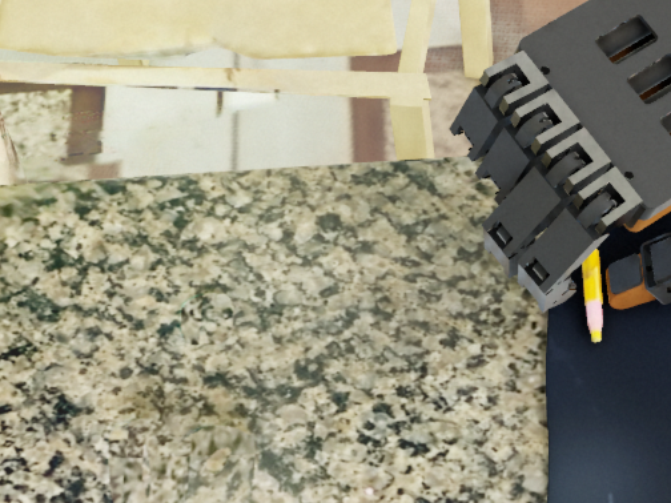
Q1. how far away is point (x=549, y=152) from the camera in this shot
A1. Around 1091 mm.

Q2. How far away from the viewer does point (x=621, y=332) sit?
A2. Around 1199 mm.

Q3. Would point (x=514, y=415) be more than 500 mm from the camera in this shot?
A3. Yes.

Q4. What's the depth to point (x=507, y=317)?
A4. Around 1221 mm.

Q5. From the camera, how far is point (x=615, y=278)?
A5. Around 1197 mm.

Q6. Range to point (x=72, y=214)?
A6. Around 1304 mm.

